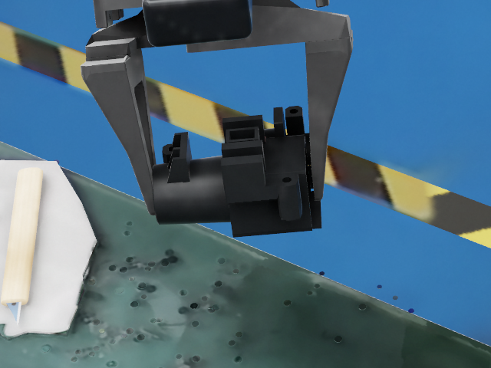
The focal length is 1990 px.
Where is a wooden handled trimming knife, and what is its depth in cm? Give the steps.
Position in the image: (26, 206)
Edge pixels: (7, 244), (34, 247)
Size in the image = sqrt((34 - 7)^2 + (247 - 244)^2) = 27 px
True size ≈ 1.5 cm
Depth = focal length * true size / size in the image = 1990 * 1.5 / 27 = 110.6 cm
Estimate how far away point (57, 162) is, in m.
1.168
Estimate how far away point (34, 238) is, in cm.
111.6
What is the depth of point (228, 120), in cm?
90.0
